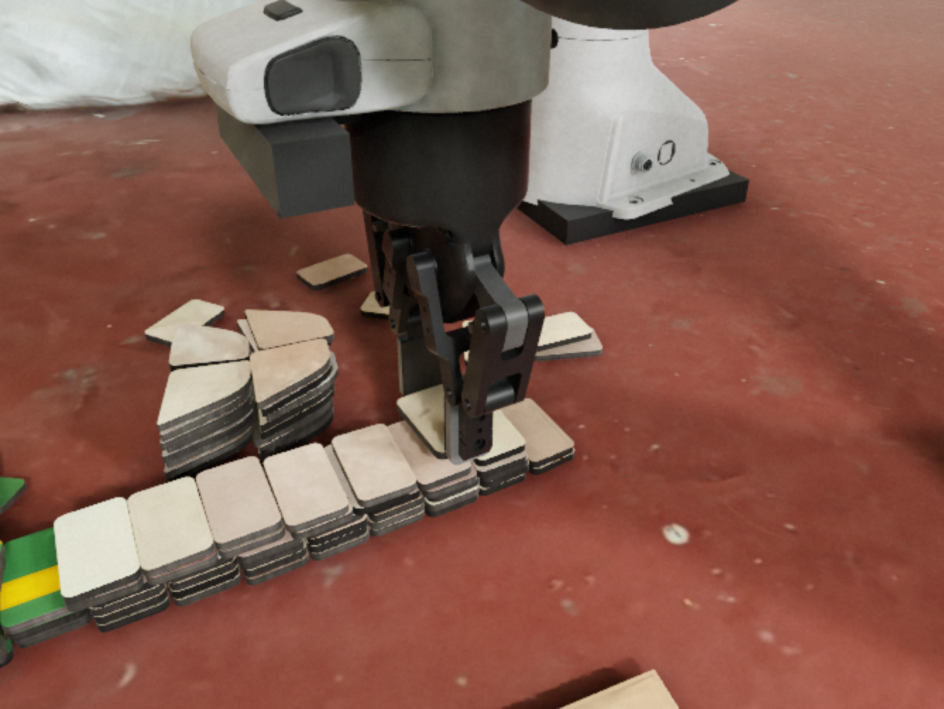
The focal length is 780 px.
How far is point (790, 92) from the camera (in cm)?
107.8
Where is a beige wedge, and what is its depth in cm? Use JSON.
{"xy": [291, 363], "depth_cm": 41.7}
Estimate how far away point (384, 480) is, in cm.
36.5
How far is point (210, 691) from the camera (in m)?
0.305
